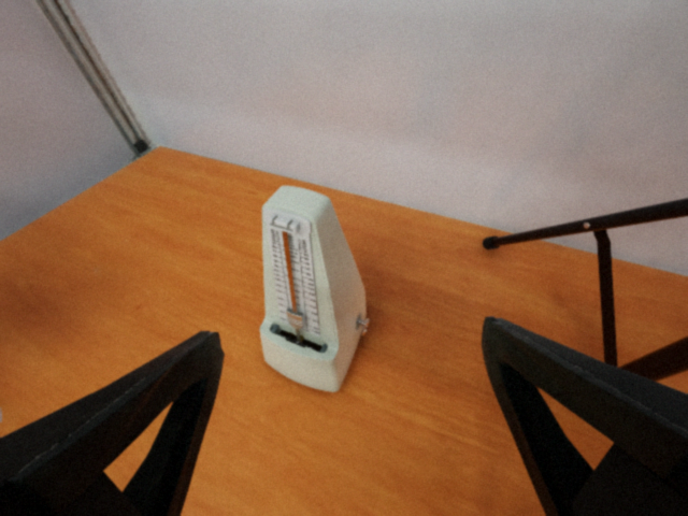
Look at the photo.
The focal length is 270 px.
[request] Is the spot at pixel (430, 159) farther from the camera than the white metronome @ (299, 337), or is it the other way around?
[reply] The spot at pixel (430, 159)
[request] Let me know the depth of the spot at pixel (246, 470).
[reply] 24.2 centimetres
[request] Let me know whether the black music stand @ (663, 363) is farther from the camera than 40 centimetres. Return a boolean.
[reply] False
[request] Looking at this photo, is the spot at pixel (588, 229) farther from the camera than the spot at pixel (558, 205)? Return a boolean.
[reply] False
